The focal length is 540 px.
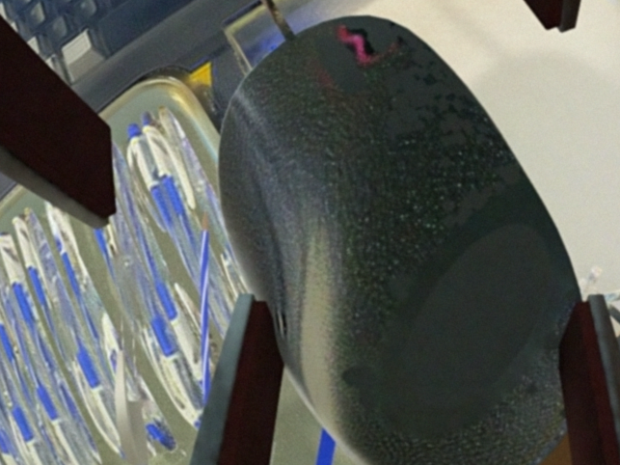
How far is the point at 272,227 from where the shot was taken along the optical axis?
0.127 meters

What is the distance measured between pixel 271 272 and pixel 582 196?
5.64 inches

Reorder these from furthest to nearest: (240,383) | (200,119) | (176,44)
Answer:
1. (176,44)
2. (200,119)
3. (240,383)

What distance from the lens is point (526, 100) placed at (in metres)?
0.212

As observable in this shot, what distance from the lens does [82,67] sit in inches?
9.73

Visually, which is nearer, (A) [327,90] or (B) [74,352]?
(A) [327,90]

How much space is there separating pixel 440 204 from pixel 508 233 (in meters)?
0.019

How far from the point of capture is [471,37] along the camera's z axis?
223 mm

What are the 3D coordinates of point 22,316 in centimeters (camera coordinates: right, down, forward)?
(-14.4, 4.3, 24.3)

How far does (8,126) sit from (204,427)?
6.4cm

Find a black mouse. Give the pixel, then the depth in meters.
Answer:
(444, 355), 0.112 meters

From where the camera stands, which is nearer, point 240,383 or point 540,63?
point 240,383

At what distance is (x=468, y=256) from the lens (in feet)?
0.393

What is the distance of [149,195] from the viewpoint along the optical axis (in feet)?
0.812

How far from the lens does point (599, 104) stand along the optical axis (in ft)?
0.669

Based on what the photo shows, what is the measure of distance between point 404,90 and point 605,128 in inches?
4.73

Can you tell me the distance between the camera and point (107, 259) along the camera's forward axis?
23.6 centimetres

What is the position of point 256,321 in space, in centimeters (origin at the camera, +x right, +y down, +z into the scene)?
(-1.2, 1.9, 11.6)
